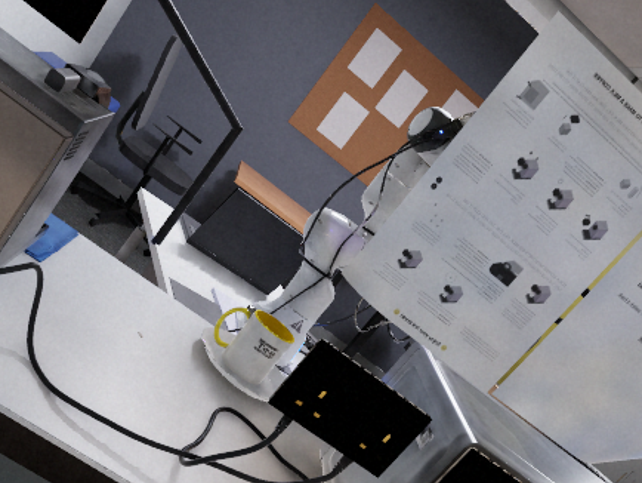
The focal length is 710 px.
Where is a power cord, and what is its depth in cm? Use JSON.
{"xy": [157, 446], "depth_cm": 78.3}
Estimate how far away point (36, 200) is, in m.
0.810
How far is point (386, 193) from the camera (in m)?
1.630
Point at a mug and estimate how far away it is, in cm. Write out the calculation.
Pixel: (250, 341)
Edges: (220, 317), (276, 363)
Size in pixels = sqrt((276 - 220)**2 + (363 - 317)**2) = 72 px
Real size ~ 12.0 cm
Depth = focal length * real size / size in pixels = 710 * 12.0 / 72 = 118.3 cm
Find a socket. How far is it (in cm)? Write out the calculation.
Pixel: (346, 388)
Edges: (293, 368), (405, 450)
Size in pixels = sqrt((405 - 293)**2 + (450 - 368)**2) = 139 px
Real size ~ 14.5 cm
Depth = focal length * real size / size in pixels = 710 * 14.5 / 139 = 74.1 cm
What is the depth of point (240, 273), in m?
2.209
